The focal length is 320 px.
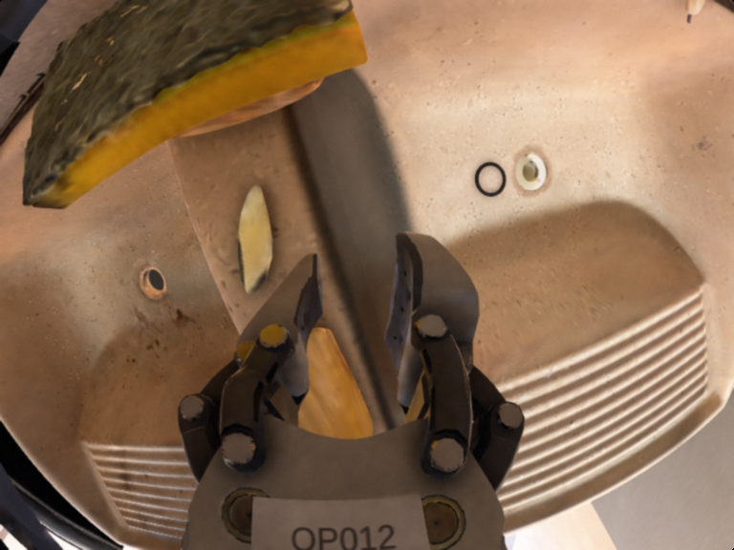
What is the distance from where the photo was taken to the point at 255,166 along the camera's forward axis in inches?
5.73

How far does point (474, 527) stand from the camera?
4.8 cm

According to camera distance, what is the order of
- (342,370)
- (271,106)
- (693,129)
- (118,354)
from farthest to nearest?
(118,354), (693,129), (342,370), (271,106)

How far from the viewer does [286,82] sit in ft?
0.22

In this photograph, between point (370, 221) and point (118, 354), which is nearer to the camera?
point (370, 221)

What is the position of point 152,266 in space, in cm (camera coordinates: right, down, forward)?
(-35.2, -1.3, 43.4)

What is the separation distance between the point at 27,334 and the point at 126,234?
11.33 inches

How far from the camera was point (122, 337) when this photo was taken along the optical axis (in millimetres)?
469

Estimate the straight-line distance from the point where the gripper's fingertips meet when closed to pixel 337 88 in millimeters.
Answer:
168

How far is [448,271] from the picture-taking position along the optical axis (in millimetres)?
86

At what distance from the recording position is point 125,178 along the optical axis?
28.4cm

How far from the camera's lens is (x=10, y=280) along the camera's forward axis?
29.4cm

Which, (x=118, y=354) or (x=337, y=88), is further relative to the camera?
(x=118, y=354)

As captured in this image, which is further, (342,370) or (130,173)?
(130,173)

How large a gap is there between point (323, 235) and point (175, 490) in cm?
47.9

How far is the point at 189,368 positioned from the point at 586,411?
595mm

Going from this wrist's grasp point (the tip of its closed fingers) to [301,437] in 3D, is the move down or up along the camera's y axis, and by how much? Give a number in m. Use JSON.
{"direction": "down", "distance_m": 0.043}

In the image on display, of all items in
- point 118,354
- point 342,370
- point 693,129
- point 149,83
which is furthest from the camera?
point 118,354

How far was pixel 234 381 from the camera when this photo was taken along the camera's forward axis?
6.6cm

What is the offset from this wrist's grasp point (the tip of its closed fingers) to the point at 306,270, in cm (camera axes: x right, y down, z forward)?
(-1.7, 0.5, -2.1)

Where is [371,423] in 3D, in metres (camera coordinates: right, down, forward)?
(0.003, 0.098, 0.193)

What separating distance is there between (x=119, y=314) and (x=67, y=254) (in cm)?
15.6

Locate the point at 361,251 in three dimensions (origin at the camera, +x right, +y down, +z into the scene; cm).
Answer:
(-0.4, -1.6, 21.9)

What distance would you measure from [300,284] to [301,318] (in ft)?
0.04

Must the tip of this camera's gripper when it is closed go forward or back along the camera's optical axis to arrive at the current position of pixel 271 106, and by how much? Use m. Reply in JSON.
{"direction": "back", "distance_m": 0.020}

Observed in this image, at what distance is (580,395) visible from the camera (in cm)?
31.2

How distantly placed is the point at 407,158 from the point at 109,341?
0.63 metres
